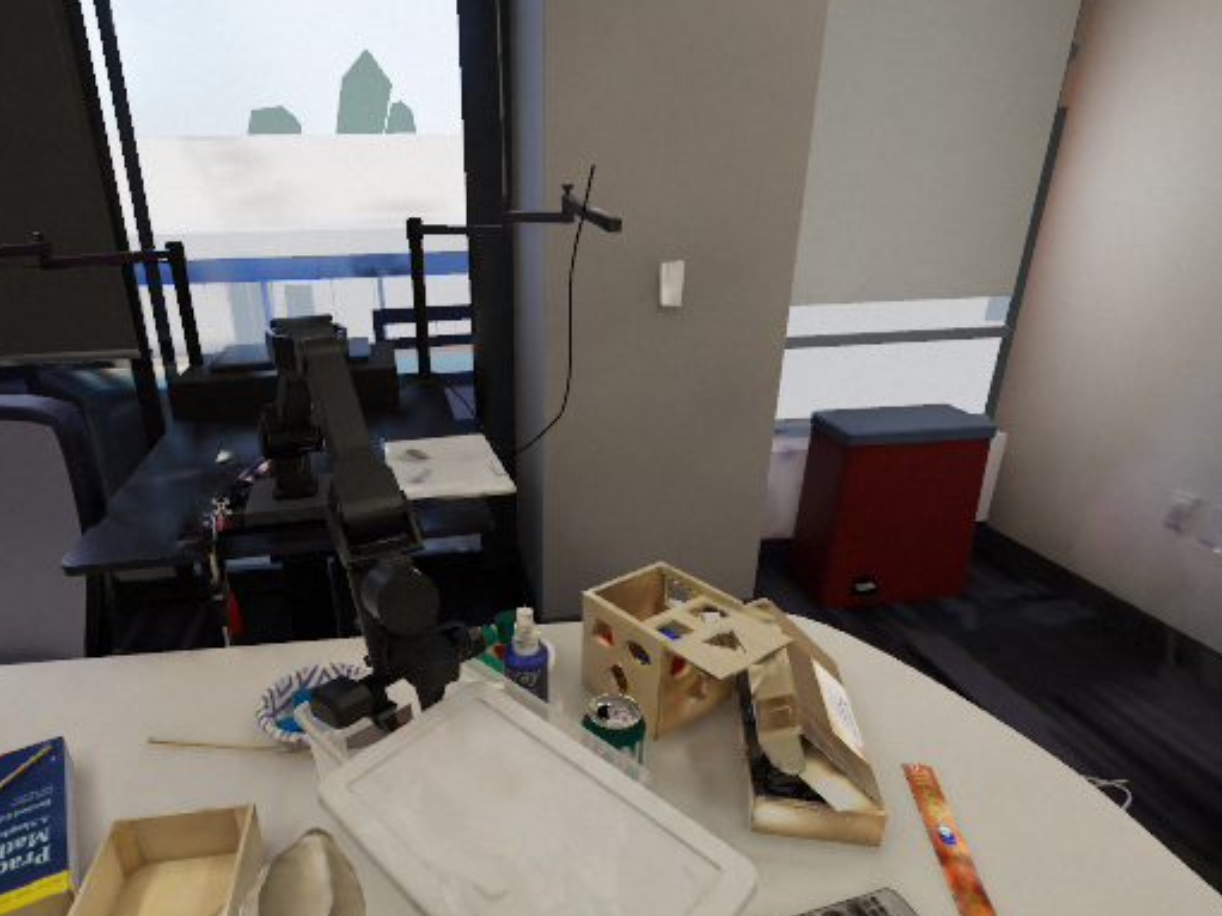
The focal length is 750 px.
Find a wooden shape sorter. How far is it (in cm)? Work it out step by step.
Location: (620, 615)
Edges: (589, 588), (731, 696)
Apparent size = √((731 − 589)² + (696 − 588)²) = 178 px
Actual size ≈ 22.8 cm
Depth = focal length × actual size / apparent size = 750 × 22.8 / 178 = 96.1 cm
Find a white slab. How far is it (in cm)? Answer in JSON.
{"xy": [462, 472], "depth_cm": 128.7}
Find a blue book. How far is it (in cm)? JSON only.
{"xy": [1, 852], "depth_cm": 70.1}
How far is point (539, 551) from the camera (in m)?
2.339
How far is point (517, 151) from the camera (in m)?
2.208
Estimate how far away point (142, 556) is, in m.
1.045
